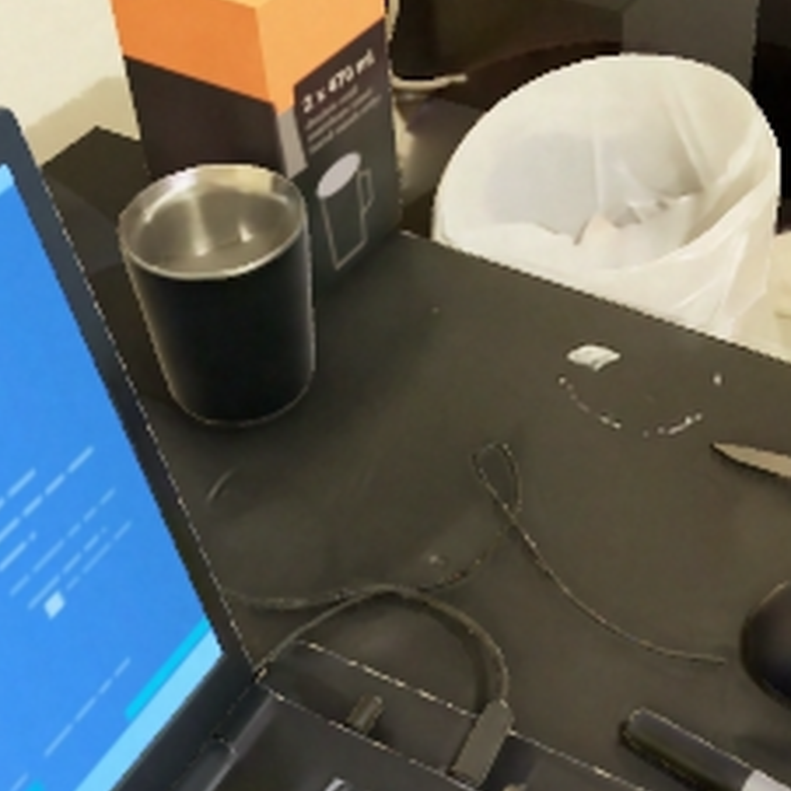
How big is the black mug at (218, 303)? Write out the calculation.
Physical span ≈ 11.4 cm
Opposite edges: (208, 165), (227, 423)
Apparent span = √((227 - 208)² + (423 - 165)²) = 259 px
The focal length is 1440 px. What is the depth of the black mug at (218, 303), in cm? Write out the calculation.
Depth = focal length · physical span / apparent span = 1440 · 11.4 / 259 = 63.4 cm
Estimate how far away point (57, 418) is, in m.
0.404
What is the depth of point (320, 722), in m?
0.489
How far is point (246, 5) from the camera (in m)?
0.599
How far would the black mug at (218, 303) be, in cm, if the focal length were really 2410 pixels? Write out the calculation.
Depth = focal length · physical span / apparent span = 2410 · 11.4 / 259 = 106.1 cm
